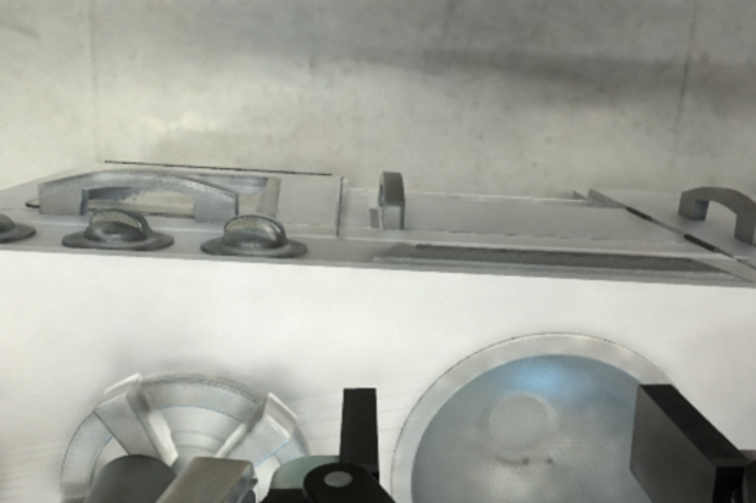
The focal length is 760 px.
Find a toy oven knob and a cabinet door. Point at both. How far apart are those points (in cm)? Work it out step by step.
Toy oven knob: at (111, 222), depth ≈ 40.8 cm
Cabinet door: at (556, 223), depth ≈ 55.0 cm
Gap in the image plane ≈ 27.6 cm
Depth gap = 55.0 - 40.8 = 14.2 cm
Distance = sqrt(gap in the image plane^2 + depth gap^2) = sqrt(27.6^2 + 14.2^2) = 31.0 cm
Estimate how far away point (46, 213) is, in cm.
48.0
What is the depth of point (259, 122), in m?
0.785
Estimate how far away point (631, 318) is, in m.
0.375
